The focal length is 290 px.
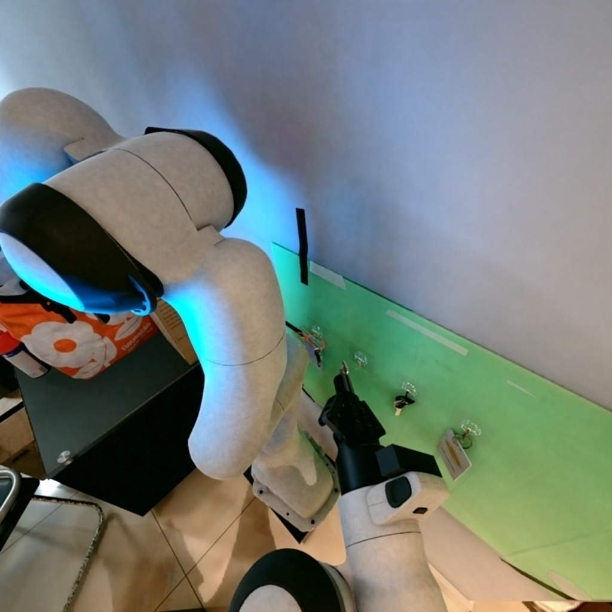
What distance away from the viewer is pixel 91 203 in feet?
0.653

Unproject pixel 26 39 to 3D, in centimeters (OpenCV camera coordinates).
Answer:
(-80.3, -76.5, 82.2)

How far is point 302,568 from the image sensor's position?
244mm

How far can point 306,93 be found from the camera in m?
0.297

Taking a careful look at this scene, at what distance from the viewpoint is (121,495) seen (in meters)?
0.987

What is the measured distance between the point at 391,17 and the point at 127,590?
1.632 meters

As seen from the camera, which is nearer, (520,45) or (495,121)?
(520,45)

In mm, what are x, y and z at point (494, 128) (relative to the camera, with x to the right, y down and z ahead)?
(137, -128, 207)

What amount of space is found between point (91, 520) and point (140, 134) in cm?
147.6

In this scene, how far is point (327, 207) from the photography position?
36.5cm

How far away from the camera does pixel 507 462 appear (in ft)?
1.290

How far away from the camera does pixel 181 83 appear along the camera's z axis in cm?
43.3

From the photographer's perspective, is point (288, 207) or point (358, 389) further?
point (358, 389)

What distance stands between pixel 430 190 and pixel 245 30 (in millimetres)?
262

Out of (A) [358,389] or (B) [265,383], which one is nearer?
(B) [265,383]

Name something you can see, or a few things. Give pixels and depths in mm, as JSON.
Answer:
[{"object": "white card", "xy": [452, 456], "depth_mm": 446}, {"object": "card holder", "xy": [315, 350], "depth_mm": 594}]

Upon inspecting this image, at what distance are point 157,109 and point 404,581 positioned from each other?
76.6 centimetres

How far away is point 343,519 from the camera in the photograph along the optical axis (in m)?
0.329
